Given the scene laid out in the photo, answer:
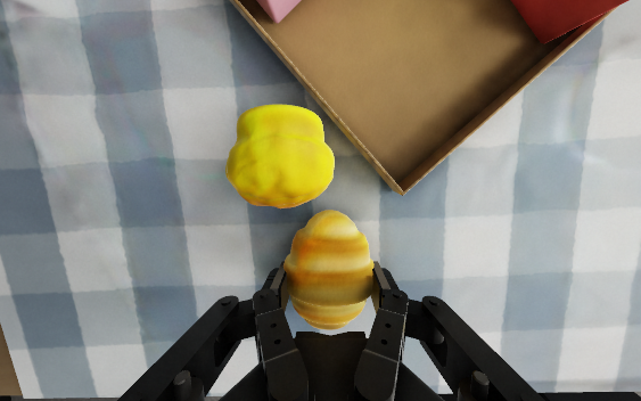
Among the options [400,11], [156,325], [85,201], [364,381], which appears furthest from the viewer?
[156,325]

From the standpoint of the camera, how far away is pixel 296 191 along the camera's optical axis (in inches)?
4.52

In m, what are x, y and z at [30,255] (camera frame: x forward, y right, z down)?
(0.195, -0.243, 0.045)

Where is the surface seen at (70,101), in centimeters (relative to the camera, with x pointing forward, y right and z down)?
(16.6, -18.7, -7.5)

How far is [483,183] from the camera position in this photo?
16.2cm

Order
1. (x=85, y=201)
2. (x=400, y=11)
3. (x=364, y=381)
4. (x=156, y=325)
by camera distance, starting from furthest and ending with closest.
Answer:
(x=156, y=325)
(x=85, y=201)
(x=400, y=11)
(x=364, y=381)

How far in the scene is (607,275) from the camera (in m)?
0.172

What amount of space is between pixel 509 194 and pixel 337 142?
142 mm

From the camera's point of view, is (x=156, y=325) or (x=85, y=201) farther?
(x=156, y=325)

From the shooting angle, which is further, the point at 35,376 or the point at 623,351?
the point at 35,376

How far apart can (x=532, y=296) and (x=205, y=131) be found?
0.302 m

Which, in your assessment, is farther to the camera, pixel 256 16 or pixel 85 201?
pixel 85 201

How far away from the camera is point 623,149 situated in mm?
150

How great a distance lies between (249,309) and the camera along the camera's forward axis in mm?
121

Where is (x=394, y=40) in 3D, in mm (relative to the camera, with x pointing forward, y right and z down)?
(141, 53, -112)

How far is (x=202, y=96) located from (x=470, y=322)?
0.948ft

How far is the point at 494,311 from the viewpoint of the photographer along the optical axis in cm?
18.4

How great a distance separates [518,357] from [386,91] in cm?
25.9

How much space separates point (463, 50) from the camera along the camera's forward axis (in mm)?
140

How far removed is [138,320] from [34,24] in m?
0.241

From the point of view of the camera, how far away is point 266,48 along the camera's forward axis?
0.493 ft

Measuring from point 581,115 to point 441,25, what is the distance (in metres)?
0.126

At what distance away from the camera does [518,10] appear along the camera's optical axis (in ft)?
0.431
